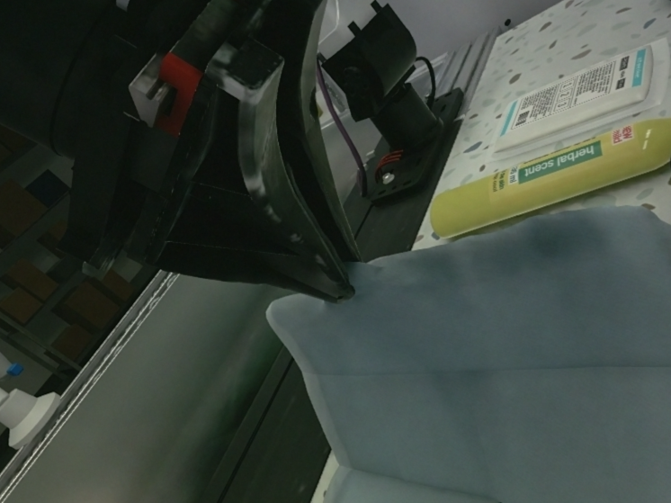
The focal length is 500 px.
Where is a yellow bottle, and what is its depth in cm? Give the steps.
Pixel: (451, 207)
Endpoints: (554, 151), (569, 197)
Apparent span = sqrt((569 - 554)^2 + (197 - 151)^2) = 48 px
Physical span ≈ 3.6 cm
Distance = focal length * physical span / apparent span = 500 * 3.6 / 48 = 37.5 cm
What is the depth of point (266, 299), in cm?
56.2
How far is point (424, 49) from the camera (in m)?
0.82
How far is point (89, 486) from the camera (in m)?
0.51
